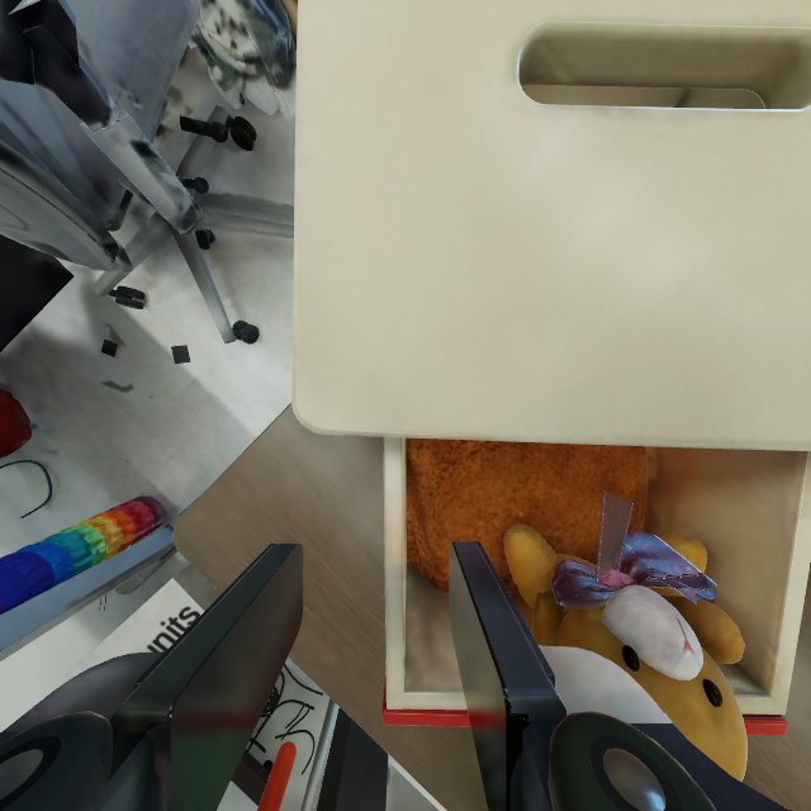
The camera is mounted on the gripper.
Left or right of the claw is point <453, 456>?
Right.

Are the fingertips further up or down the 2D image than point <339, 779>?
Up.

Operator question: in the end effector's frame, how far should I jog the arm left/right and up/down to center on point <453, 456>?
Right: 2.7 cm, then up: 2.4 cm.

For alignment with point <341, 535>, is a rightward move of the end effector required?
No.

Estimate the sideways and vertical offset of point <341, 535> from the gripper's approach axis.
Left: 3.3 cm, then down: 3.6 cm.

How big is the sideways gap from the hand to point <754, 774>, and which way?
Right: 23.0 cm.

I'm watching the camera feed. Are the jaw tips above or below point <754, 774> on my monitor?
Above.

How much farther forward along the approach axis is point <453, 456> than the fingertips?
4.2 cm.

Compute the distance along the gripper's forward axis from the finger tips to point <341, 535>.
9.9 cm.

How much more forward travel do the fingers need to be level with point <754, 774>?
10.1 cm.

